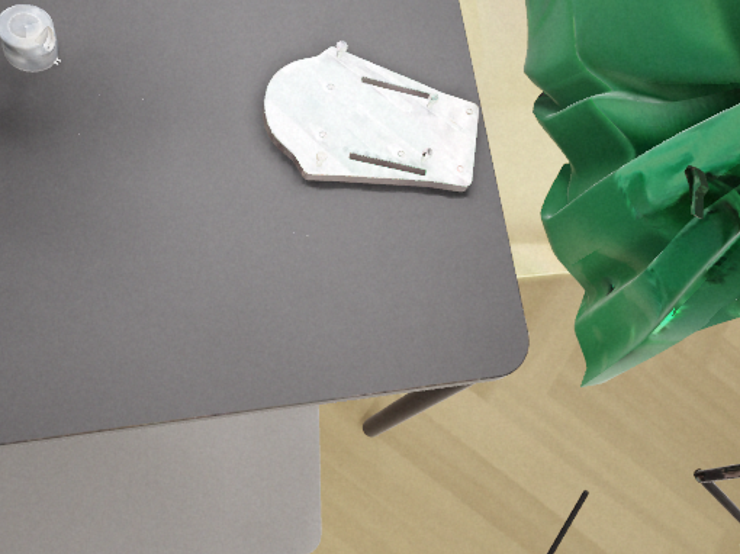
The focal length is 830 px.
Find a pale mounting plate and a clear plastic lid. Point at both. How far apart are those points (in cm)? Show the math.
Pale mounting plate: at (321, 132), depth ≈ 103.5 cm
Clear plastic lid: at (28, 52), depth ≈ 93.7 cm
Offset in the image plane ≈ 32.5 cm
Depth offset = 103.5 − 93.7 = 9.8 cm
Straight-line distance = √(offset in the image plane² + depth offset²) = √(32.5² + 9.8²) = 33.9 cm
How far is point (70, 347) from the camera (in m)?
0.885
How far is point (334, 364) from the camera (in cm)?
96.4
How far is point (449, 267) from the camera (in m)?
1.050
